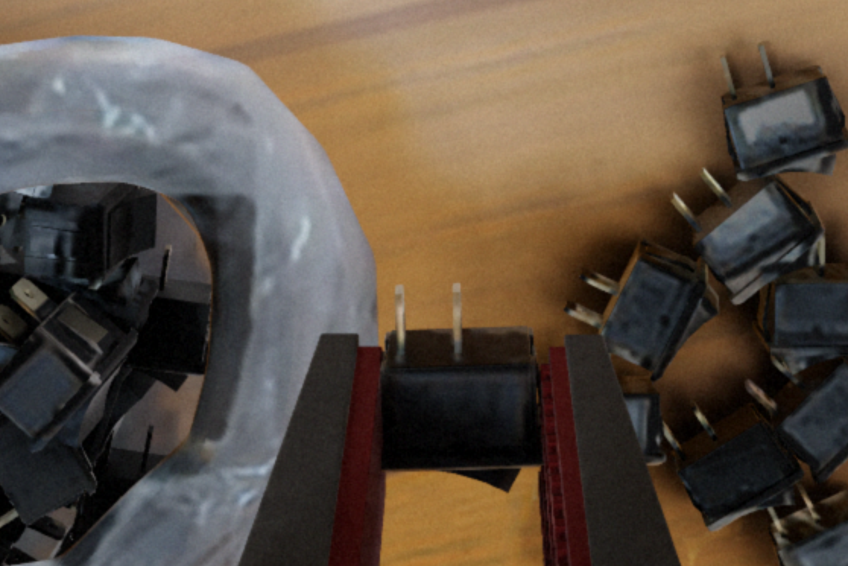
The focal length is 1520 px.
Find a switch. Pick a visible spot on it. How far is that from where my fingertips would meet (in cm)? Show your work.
Where the fingertips would meet: pixel (461, 430), depth ~ 18.8 cm
Switch: pixel (449, 405), depth ~ 18.2 cm
Forward = object depth - fingertip depth = 18.2 - 18.8 = -0.6 cm
Right of the fingertips ~ -0.1 cm
Down from the fingertips ~ -0.4 cm
Total distance = sqrt(forward**2 + right**2 + down**2) = sqrt((-0.6)**2 + (-0.1)**2 + (-0.4)**2) = 0.7 cm
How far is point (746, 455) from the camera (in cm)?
28.1
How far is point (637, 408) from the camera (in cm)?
27.9
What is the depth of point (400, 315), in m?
0.184
